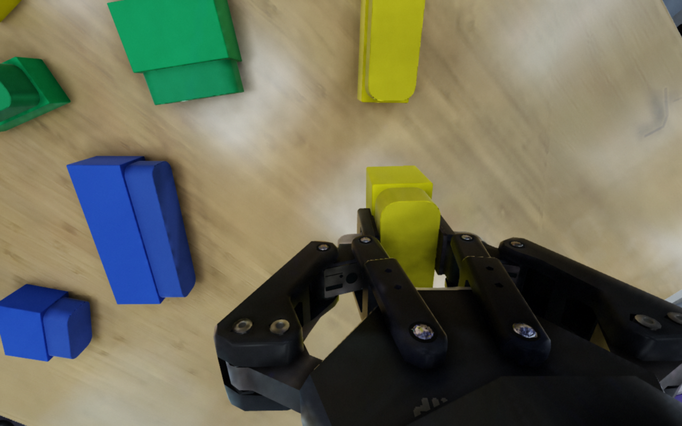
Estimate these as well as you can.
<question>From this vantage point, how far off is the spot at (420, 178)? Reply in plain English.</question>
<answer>6.3 in.</answer>
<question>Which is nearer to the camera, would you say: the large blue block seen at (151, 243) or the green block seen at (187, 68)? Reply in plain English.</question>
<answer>I'd say the green block.</answer>
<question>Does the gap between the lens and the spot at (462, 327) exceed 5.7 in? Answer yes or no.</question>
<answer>No</answer>
